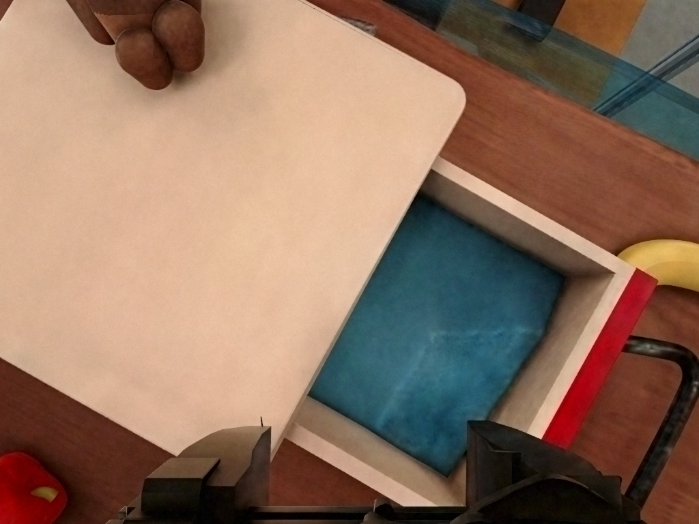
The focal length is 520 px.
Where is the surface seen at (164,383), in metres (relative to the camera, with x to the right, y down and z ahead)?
(-0.060, 0.039, 0.168)

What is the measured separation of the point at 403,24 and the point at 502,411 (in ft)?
0.66

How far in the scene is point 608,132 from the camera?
0.28 m

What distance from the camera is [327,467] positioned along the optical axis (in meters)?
0.27

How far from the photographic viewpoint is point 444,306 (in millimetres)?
233

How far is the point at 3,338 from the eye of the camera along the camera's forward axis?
0.555ft

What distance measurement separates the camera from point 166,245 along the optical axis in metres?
0.17

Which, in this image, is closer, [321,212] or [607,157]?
[321,212]

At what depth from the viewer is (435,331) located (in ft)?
0.77

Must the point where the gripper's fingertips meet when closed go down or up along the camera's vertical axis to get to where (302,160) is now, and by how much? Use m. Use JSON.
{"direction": "up", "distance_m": 0.088}

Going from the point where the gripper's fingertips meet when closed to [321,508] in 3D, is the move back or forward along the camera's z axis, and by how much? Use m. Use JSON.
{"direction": "back", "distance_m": 0.039}

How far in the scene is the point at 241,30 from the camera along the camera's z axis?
174 millimetres

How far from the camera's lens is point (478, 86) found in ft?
0.91

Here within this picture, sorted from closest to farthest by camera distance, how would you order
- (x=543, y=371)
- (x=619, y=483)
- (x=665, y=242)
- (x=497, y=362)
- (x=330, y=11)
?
(x=619, y=483) < (x=543, y=371) < (x=497, y=362) < (x=665, y=242) < (x=330, y=11)

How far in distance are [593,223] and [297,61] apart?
0.18 m

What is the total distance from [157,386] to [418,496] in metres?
0.10

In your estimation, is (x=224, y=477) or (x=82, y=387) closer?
(x=224, y=477)

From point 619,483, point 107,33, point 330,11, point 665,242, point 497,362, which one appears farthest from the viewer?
point 330,11

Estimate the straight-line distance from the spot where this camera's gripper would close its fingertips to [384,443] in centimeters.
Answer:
8.8

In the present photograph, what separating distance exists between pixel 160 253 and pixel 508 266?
141mm

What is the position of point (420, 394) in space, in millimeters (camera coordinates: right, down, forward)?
(31, 58, 228)

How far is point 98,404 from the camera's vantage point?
0.17m

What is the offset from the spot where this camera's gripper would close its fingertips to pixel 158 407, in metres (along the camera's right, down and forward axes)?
(-0.067, -0.008, 0.027)

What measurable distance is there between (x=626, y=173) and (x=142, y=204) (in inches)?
9.43

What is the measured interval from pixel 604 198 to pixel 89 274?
24.5 centimetres

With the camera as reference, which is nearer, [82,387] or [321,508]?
[321,508]

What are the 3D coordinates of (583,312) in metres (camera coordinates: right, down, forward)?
(0.086, 0.019, 0.192)
